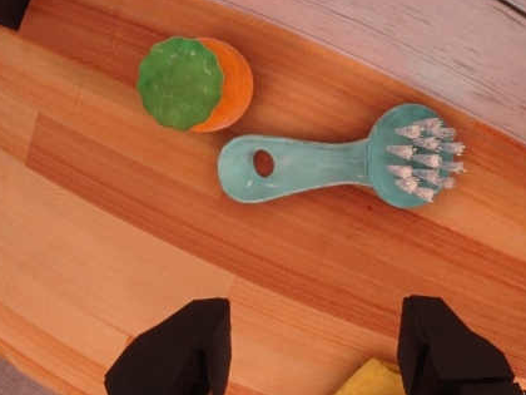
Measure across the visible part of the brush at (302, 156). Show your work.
Real size ≈ 9.5 cm
Edge pixels: (219, 156), (453, 156)
Size in pixels = 453 − 219 = 234 px
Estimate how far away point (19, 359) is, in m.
0.196
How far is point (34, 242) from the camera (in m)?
0.183
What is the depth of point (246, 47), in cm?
16.6
